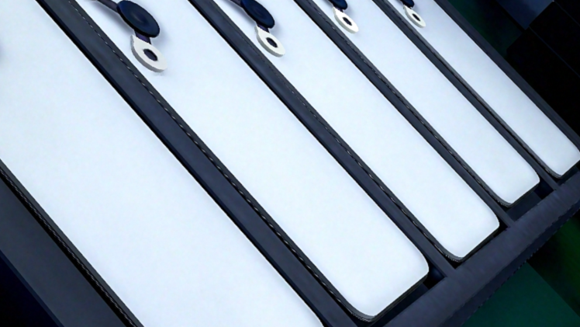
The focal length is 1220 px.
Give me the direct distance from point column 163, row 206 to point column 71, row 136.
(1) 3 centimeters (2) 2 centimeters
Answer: (1)
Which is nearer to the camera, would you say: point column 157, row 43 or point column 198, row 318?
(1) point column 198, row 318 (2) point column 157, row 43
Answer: (1)
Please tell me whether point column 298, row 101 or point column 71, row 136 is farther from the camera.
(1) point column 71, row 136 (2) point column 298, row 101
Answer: (2)
